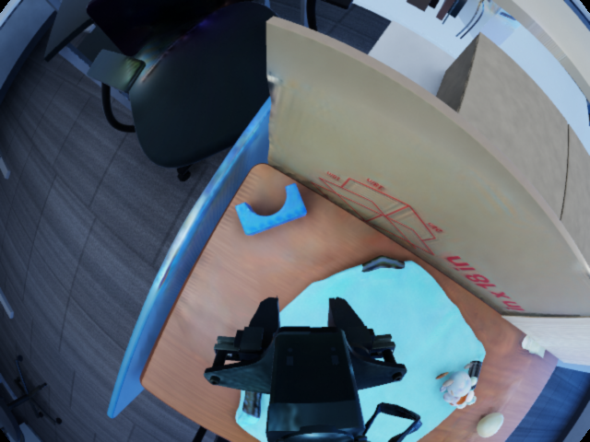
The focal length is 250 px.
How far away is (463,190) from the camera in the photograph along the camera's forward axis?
0.12 metres

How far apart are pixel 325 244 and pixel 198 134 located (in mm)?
430

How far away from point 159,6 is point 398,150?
2.533 feet

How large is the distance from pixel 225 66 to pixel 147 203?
2.316ft

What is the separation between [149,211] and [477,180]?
1.11 meters

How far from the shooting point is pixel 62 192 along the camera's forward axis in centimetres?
95.8

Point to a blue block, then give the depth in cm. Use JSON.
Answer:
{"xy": [292, 204], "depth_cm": 22.1}

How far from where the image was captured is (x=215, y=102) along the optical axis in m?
0.52

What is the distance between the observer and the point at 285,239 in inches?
9.81

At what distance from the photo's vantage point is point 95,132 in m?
0.98

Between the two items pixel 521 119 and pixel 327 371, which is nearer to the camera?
pixel 327 371

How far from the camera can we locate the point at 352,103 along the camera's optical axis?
11.9 centimetres

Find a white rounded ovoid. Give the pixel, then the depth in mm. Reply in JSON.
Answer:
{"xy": [489, 424], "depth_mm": 203}

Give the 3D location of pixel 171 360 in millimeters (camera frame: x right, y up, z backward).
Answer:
(-148, -167, -240)

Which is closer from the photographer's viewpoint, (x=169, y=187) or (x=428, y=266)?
(x=428, y=266)

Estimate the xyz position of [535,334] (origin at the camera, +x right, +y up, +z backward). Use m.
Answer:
(0.353, -0.167, -0.214)

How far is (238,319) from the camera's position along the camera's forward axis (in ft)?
0.80

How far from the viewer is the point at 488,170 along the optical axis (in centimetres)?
9.9
